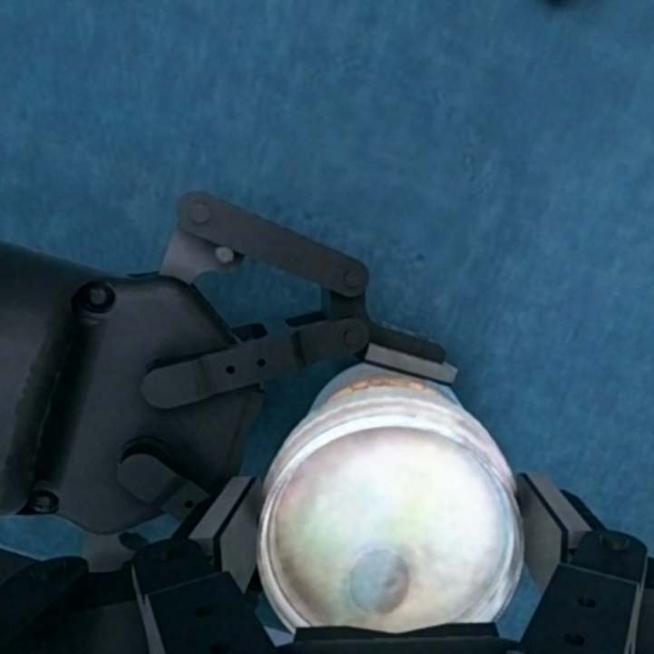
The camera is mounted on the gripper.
The spot at pixel <61, 119> lies at roughly 9.1 inches from the camera.
In camera coordinates, the spot at pixel <520, 85> has a depth of 8.3 inches.
The spot at pixel <520, 35> is at a depth of 8.3 inches.
The 3D distance between the spot at pixel <539, 273> and the spot at pixel <520, 35> comes to 3.7 inches.
Straight-line distance, the spot at pixel <181, 348> to the spot at pixel <520, 85>: 6.6 inches.
Comparing how far the spot at pixel <181, 348> and the spot at pixel <539, 273> are from the camera, the farther is the spot at pixel <539, 273>.
